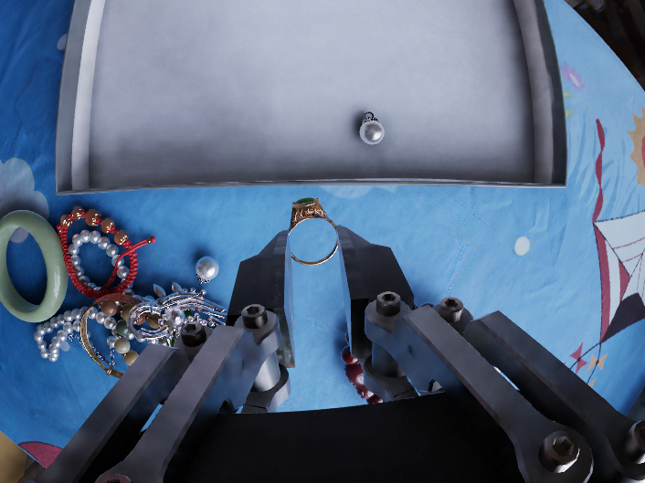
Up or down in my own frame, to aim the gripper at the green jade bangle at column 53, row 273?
Down.
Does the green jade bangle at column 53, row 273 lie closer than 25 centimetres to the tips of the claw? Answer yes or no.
Yes.
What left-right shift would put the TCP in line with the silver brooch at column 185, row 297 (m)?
0.071 metres left.
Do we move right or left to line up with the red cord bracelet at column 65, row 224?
Left.
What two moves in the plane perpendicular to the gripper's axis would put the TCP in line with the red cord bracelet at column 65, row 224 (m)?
0.157 metres left, 0.015 metres down.
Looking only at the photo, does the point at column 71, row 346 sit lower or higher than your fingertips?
Lower.
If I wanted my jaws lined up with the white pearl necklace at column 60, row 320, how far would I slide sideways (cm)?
17.1 centimetres left.
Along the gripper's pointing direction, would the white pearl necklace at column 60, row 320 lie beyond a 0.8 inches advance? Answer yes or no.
Yes.
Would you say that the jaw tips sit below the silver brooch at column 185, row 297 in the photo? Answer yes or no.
No.
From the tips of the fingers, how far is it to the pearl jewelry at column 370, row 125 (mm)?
79 millimetres.
